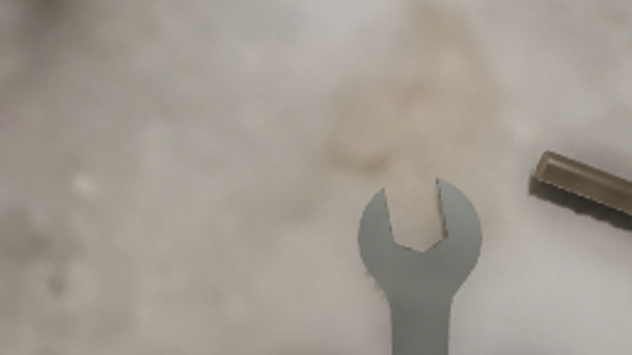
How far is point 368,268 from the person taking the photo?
83 mm

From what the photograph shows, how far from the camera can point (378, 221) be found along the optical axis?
8.2 centimetres

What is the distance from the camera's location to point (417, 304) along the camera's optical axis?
8.1cm

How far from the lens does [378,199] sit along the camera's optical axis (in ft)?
0.270

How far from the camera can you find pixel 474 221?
0.078 metres

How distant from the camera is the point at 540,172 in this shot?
0.072m

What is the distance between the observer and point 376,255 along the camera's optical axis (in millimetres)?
83

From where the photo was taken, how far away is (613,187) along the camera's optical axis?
0.219 ft

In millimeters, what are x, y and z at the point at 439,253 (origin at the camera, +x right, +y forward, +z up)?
(26, 80, -15)

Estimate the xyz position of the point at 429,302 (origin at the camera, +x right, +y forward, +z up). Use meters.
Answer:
(0.024, 0.080, -0.025)

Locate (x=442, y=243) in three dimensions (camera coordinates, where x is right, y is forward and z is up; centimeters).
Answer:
(2.6, 7.9, -1.3)

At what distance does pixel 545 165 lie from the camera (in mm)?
70
